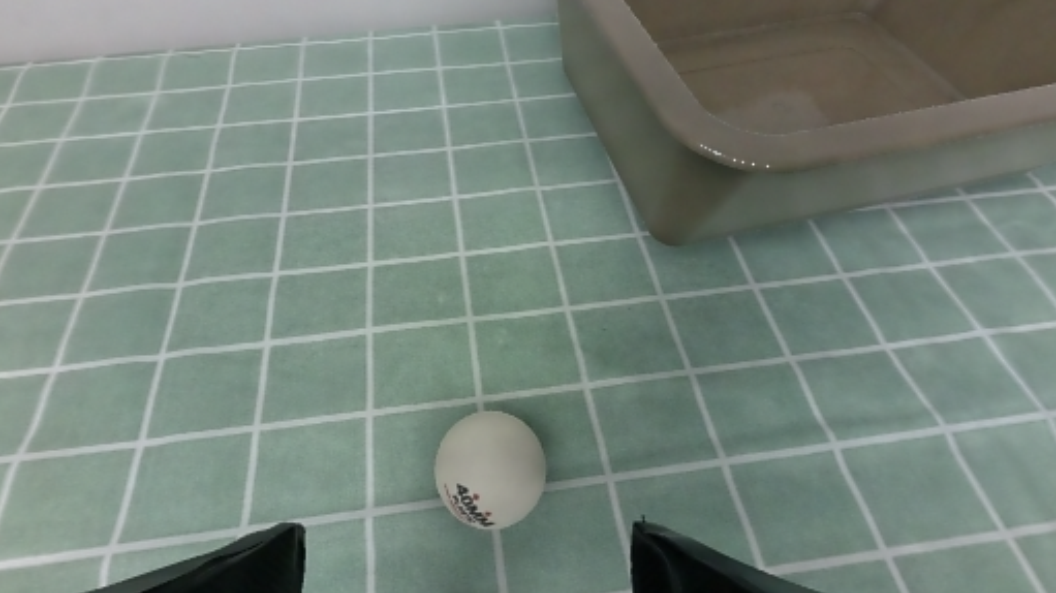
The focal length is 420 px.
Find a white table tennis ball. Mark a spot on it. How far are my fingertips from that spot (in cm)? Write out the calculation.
Where the fingertips would meet: at (474, 560), depth ≈ 9.8 cm
White table tennis ball: at (482, 457), depth ≈ 13.5 cm
Forward = object depth − fingertip depth = 13.5 − 9.8 = 3.7 cm
Right of the fingertips ≈ 0.1 cm
Down from the fingertips ≈ -1.1 cm
Total distance = √(forward² + right² + down²) = √(3.7² + 0.1² + (-1.1)²) = 3.9 cm
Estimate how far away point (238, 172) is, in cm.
24.7
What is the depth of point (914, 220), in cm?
23.0
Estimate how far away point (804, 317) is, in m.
0.203
